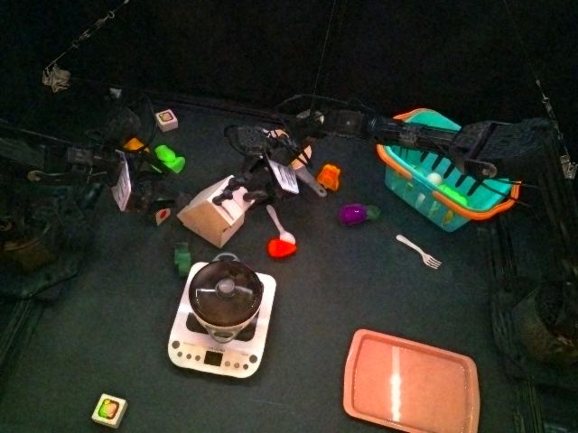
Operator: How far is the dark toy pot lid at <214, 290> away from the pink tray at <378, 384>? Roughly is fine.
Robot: 32 centimeters
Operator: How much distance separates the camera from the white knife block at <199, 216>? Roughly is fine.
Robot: 88 centimeters
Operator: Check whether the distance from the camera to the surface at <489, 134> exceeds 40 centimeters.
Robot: Yes
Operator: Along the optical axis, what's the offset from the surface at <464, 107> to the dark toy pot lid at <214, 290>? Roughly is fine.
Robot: -28 centimeters
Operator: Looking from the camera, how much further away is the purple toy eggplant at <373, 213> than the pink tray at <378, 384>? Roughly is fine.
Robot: 17 centimeters
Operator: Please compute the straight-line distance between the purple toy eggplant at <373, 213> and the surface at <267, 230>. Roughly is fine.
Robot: 22 centimeters
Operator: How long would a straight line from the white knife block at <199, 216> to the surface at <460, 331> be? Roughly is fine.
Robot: 52 centimeters
